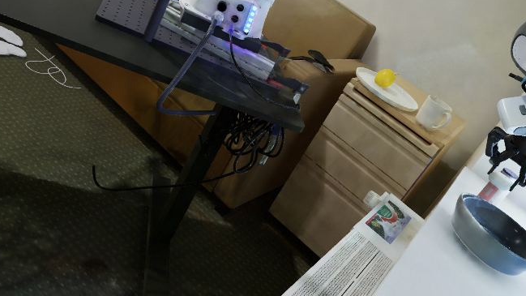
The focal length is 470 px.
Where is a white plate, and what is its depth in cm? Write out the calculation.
Location: (391, 92)
Endpoints: (355, 71), (417, 108)
Apparent size = sqrt((417 - 355)**2 + (108 - 71)**2) = 72 px
Actual size ~ 26.9 cm
Depth = focal length * actual size / apparent size = 470 * 26.9 / 72 = 175.6 cm
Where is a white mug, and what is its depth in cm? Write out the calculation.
Location: (427, 119)
Endpoints: (421, 107), (448, 124)
Apparent size = sqrt((448 - 421)**2 + (124 - 107)**2) = 32 px
Actual size ~ 11.0 cm
Depth = focal length * actual size / apparent size = 470 * 11.0 / 32 = 161.6 cm
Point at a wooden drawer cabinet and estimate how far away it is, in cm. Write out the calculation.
Location: (396, 156)
Endpoints: (332, 109), (419, 174)
Apparent size = sqrt((419 - 332)**2 + (174 - 109)**2) = 109 px
Actual size ~ 38.2 cm
Depth = focal length * actual size / apparent size = 470 * 38.2 / 109 = 164.7 cm
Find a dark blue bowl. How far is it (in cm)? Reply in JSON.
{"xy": [490, 225], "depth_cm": 96.2}
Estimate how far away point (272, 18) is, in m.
2.243
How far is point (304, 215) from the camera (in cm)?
183.0
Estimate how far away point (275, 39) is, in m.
2.229
